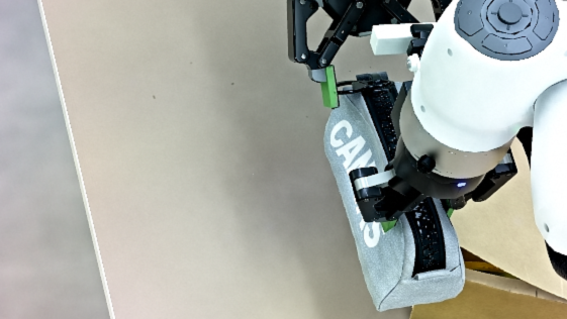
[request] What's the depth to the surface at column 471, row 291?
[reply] 1.65 m
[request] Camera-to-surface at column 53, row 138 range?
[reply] 2.95 m
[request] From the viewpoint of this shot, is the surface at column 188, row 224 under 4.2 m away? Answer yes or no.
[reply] yes
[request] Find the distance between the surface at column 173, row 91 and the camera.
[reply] 1.87 m
